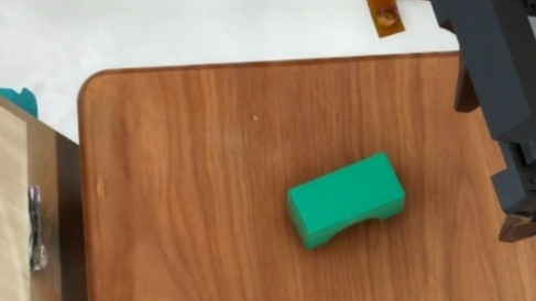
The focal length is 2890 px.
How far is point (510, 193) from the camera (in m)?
1.38
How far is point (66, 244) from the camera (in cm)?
169.1
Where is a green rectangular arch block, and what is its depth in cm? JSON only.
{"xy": [349, 187], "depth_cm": 162.7}
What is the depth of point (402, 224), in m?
1.66
